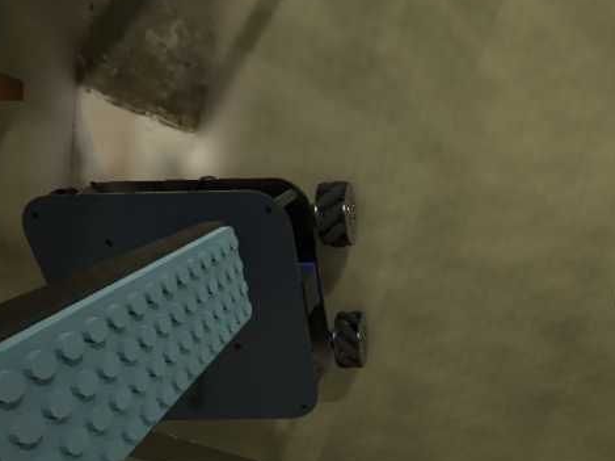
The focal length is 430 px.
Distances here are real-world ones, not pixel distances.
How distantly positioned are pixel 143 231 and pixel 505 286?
2.569 feet

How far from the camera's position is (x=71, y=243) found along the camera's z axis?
928 mm

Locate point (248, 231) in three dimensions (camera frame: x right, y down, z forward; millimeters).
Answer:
(-82, 16, 826)

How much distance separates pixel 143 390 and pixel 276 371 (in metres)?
0.874

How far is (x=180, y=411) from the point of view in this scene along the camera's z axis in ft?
3.251

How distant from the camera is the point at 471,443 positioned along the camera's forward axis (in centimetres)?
112.6

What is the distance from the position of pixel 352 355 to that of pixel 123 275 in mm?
956

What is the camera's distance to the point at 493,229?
95.2 centimetres

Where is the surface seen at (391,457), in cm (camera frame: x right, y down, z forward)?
(26.6, 71.5, 121.5)

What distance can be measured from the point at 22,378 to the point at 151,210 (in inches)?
33.13

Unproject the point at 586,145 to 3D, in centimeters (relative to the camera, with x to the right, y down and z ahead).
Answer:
(61.9, -18.8, 84.7)

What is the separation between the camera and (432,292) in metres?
1.037

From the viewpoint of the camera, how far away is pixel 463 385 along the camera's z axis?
108.2cm

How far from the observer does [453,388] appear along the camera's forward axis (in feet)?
3.586

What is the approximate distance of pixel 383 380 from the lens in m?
1.146

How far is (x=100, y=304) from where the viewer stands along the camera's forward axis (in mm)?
65
